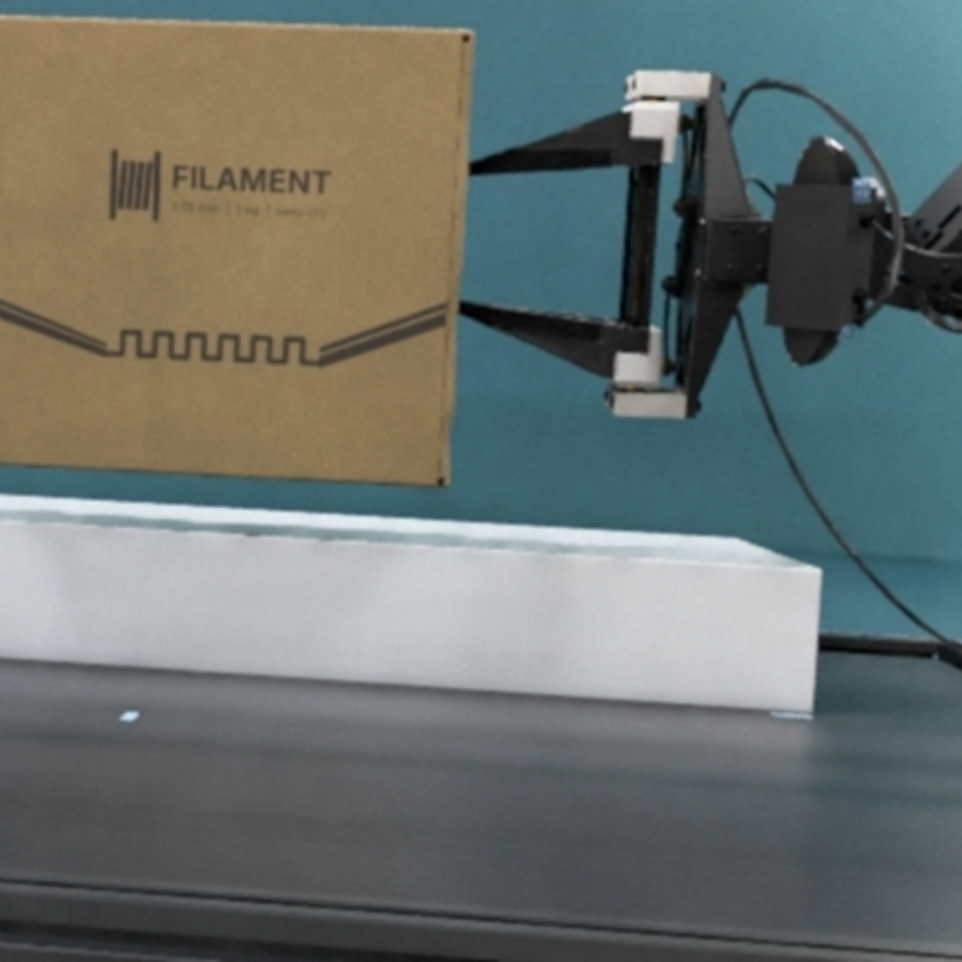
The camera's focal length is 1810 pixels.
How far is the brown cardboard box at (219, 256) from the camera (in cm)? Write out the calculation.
Physical size: about 19.8 cm
Opposite edges: (211, 476), (228, 22)
Size in the image = sqrt((228 - 211)^2 + (476 - 22)^2) = 454 px
Distance from the camera = focal length * physical size / size in the image = 1810 * 19.8 / 454 = 78.9 cm
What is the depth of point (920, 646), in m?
1.060
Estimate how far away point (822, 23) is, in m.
1.080
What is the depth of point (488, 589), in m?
0.834
